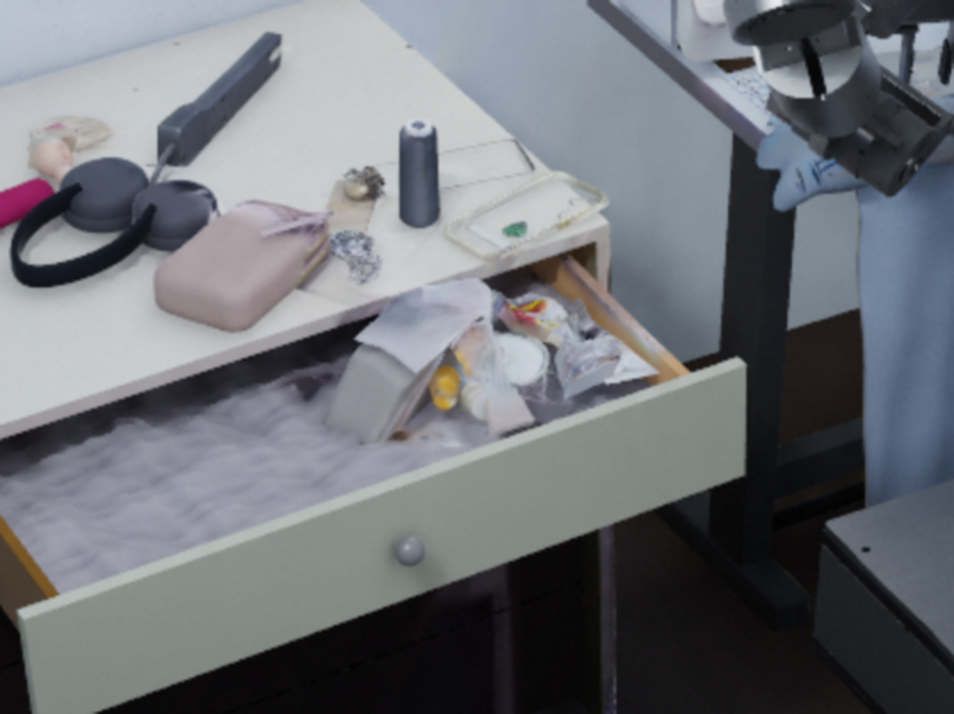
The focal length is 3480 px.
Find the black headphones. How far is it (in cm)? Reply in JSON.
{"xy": [163, 226], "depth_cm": 358.5}
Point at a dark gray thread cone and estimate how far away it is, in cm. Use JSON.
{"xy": [423, 206], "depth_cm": 360.3}
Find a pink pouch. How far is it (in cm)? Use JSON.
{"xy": [240, 242], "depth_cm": 353.8}
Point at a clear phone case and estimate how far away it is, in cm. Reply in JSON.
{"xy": [548, 206], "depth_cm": 364.5}
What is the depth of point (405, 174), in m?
3.586
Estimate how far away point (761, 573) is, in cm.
419.2
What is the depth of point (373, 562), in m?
3.334
